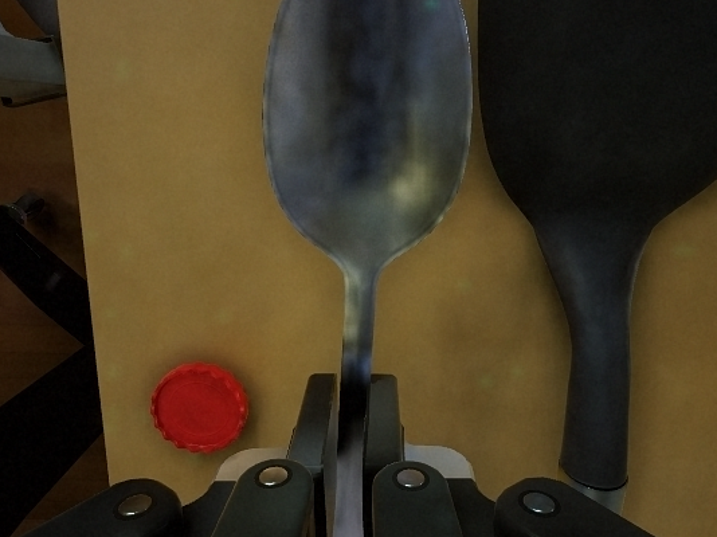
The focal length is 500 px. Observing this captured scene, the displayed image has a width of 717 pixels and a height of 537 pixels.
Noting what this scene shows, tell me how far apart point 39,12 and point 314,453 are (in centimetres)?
45.0

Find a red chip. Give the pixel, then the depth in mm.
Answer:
(180, 399), 171 mm

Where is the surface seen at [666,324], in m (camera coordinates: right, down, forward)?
(0.103, 0.019, 0.164)

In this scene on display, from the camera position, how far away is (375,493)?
0.242 feet

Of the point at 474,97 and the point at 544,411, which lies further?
the point at 544,411

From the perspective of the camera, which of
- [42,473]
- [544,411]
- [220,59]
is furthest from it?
[42,473]

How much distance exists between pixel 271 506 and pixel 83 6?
14.8 cm

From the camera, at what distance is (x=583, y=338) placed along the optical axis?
0.144 metres

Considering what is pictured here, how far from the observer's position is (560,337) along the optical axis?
0.166m

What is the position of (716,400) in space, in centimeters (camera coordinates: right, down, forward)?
(12.5, 4.6, 17.0)

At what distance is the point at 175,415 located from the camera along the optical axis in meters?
0.172

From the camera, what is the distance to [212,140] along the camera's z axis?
15.4 cm

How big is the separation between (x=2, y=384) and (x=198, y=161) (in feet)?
3.653

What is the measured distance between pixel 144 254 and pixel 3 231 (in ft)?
2.735

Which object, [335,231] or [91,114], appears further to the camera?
[91,114]

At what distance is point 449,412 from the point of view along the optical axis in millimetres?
174

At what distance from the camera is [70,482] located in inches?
41.85

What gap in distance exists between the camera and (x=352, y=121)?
105 mm
